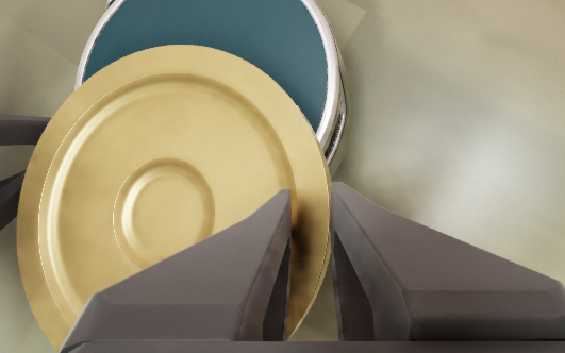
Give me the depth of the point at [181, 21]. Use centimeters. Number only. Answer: 17.5
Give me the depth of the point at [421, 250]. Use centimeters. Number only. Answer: 6.1
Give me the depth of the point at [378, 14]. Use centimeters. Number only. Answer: 20.6
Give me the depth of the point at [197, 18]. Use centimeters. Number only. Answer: 17.3
